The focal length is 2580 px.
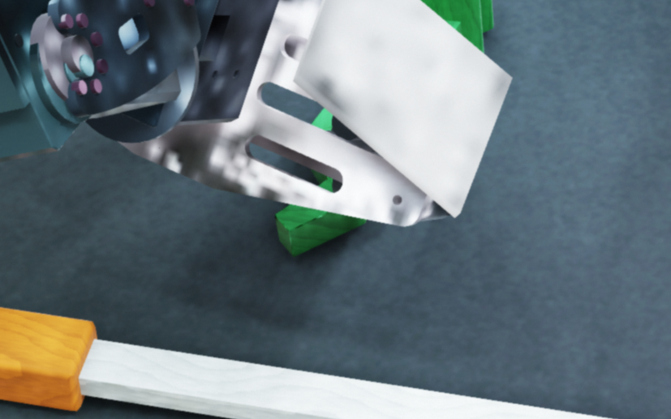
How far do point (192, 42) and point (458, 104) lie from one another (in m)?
0.077

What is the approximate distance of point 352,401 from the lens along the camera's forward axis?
75.5 centimetres

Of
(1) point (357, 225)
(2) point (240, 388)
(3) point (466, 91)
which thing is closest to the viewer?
(3) point (466, 91)

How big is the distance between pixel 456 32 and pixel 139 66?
98mm

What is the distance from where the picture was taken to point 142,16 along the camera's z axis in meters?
0.641

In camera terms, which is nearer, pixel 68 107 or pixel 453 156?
pixel 68 107

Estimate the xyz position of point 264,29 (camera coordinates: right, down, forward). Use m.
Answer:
(-0.020, -0.050, 0.715)

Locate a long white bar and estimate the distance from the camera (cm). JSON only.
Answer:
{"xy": [111, 371], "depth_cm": 76.7}

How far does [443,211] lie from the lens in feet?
2.347

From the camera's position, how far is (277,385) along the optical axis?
761 millimetres

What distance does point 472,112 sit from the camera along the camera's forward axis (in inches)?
27.13

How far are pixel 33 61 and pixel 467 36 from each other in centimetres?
27.5

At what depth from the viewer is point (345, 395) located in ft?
2.483

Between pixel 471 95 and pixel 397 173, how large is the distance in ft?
0.103

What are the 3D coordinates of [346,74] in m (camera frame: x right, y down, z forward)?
(0.003, -0.037, 0.696)

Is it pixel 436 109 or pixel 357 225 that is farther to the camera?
pixel 357 225

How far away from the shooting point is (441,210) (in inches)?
28.10

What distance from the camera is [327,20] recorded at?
69.7 cm
